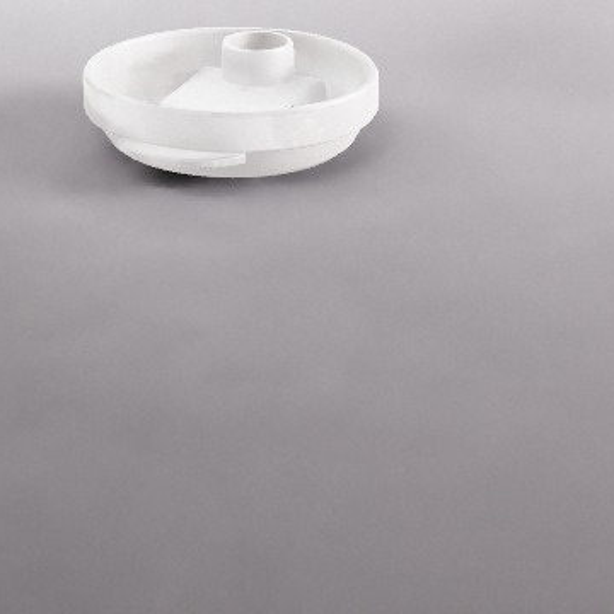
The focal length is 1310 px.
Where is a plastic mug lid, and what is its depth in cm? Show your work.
Position in the image: (196, 130)
Edges: (83, 102), (378, 102)
Size in pixels = 378 - 83 = 295 px
Real size ≈ 8.3 cm
Distance = focal length * real size / size in pixels = 1310 * 8.3 / 295 = 36.9 cm
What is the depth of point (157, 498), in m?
0.228
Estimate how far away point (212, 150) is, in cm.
35.3
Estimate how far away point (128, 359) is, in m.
0.272
